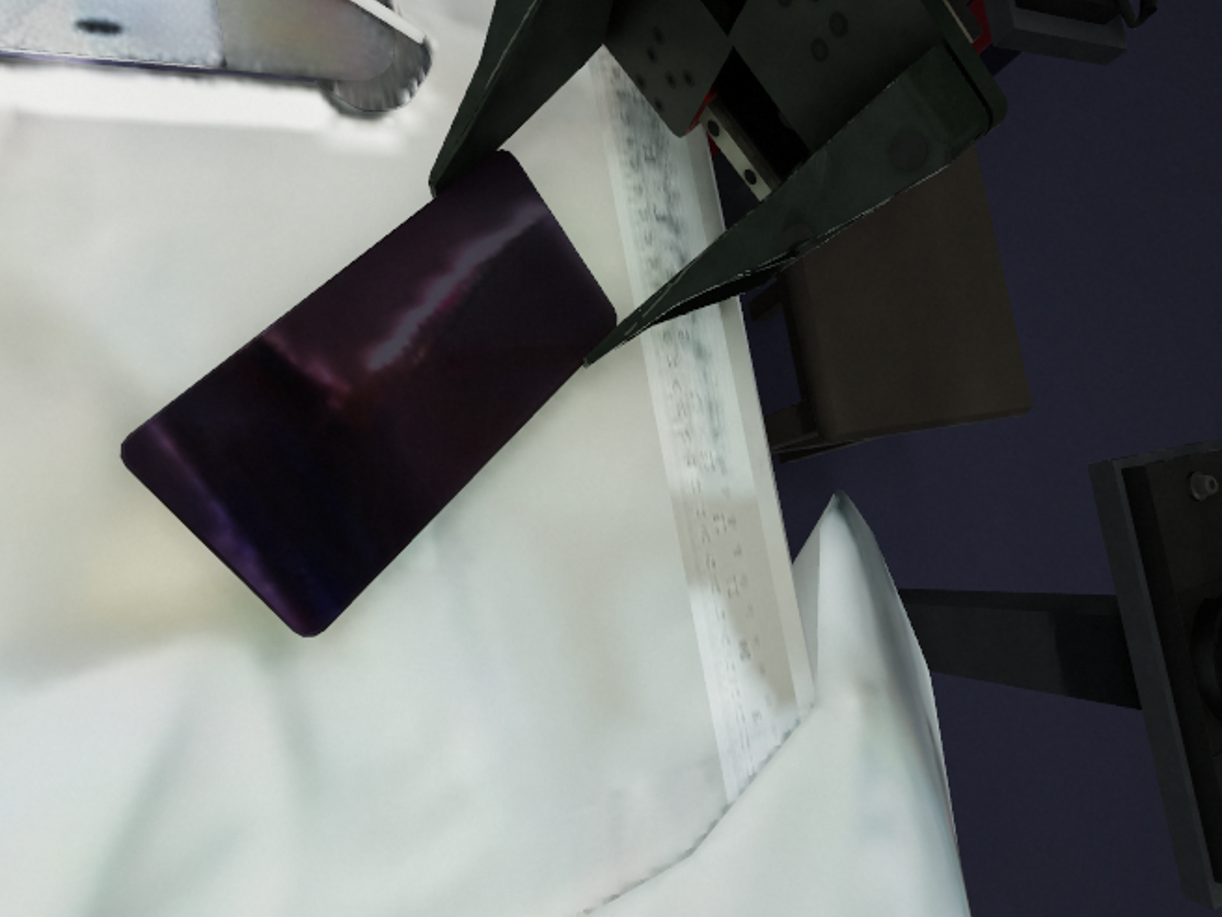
[request] The dark phone width?
(a) 2.8 inches
(b) 1.6 inches
(c) 0.9 inches
(d) 0.6 inches
[reply] (a)
[request] Estimate the physical length of the dark phone from the picture.
(a) 5.8 inches
(b) 1.3 inches
(c) 0.6 inches
(d) 2.7 inches
[reply] (a)
[request] How far from the camera would you say the dark phone is?
(a) 7.1 inches
(b) 14.4 inches
(c) 3.5 inches
[reply] (a)
